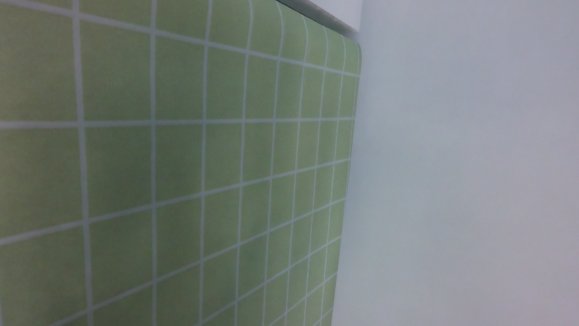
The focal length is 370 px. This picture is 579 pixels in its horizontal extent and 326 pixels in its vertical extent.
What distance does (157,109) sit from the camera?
8.05 inches

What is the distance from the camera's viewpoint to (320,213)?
398 mm

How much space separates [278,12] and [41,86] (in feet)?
0.602

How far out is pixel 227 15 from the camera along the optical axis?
238 millimetres

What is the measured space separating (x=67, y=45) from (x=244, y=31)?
0.120 meters

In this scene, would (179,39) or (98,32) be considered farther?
(179,39)

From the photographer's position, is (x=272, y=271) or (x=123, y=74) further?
(x=272, y=271)

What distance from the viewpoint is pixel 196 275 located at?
249 millimetres

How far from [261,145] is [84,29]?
150 mm

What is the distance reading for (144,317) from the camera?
0.708 ft

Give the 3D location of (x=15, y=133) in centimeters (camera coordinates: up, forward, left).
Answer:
(1.2, 14.8, 11.1)

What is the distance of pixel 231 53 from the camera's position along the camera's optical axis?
24.9cm

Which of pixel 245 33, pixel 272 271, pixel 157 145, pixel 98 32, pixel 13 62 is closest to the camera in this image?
pixel 13 62

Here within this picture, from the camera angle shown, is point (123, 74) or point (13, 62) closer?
point (13, 62)

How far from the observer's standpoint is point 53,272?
0.549 feet

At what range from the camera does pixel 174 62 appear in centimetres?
21.1

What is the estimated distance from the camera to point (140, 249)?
20.7cm

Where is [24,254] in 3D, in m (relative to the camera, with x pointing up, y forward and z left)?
(-0.040, 0.156, 0.114)

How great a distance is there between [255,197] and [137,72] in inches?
5.39

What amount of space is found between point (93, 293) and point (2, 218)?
0.199 feet

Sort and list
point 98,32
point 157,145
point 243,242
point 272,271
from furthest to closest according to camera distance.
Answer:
point 272,271, point 243,242, point 157,145, point 98,32

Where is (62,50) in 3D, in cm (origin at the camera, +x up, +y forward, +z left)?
(4.8, 15.9, 9.8)

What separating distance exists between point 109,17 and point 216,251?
0.161 metres
